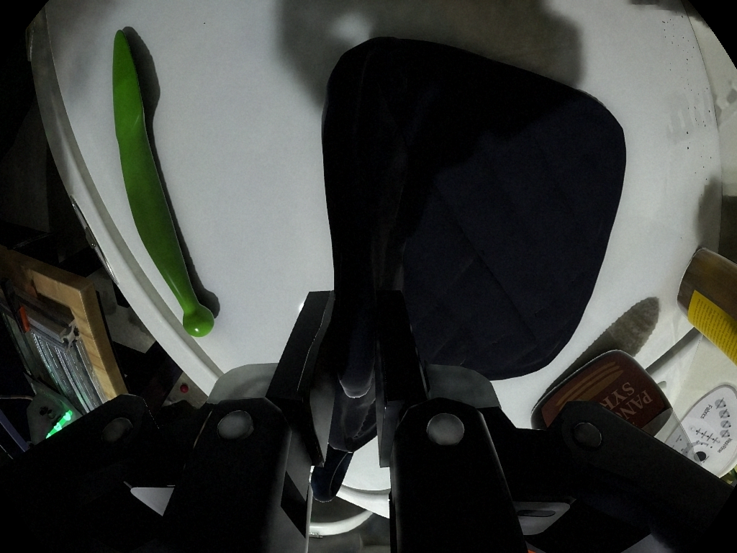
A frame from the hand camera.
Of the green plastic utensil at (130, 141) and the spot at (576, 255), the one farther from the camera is the spot at (576, 255).
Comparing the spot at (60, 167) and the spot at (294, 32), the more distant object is the spot at (60, 167).
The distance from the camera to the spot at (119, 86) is 81 millimetres.
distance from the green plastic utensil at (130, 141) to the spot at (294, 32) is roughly 89 millimetres
